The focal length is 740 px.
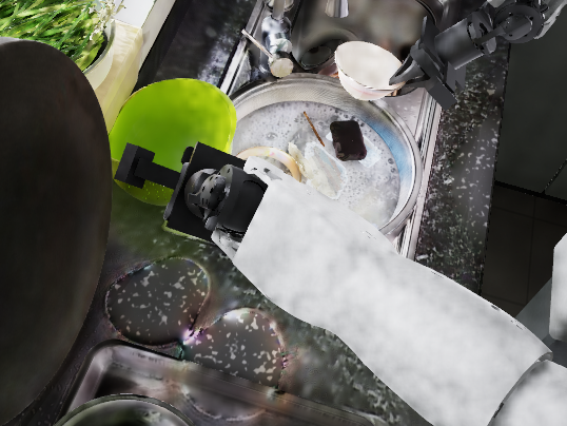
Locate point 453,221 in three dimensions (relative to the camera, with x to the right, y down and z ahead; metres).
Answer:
(0.264, 0.014, 1.141)

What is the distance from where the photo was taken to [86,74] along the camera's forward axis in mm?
941

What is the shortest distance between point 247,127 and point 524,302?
44.08 inches

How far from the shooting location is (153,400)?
87.5 cm

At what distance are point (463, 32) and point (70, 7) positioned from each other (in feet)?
1.761

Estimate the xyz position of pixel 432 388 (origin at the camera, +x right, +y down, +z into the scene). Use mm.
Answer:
(111, 131, 548)

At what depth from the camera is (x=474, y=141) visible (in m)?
1.235

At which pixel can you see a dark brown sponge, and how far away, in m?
(355,146), 1.231 m

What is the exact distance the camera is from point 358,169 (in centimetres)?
122.6

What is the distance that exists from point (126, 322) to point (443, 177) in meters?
0.545

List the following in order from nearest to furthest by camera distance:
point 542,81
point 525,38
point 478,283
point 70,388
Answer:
point 70,388, point 525,38, point 478,283, point 542,81

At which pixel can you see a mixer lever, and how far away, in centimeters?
[277,61], 119.9 centimeters

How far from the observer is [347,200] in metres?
1.188

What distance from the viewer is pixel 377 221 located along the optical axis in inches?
46.22

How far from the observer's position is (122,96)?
1.074 metres

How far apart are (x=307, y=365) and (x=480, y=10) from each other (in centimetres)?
55.6

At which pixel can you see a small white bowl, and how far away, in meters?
(362, 64), 1.172 meters

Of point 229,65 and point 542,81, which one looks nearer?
point 229,65

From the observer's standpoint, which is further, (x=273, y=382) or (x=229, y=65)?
(x=229, y=65)

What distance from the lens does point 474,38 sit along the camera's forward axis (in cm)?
101.6
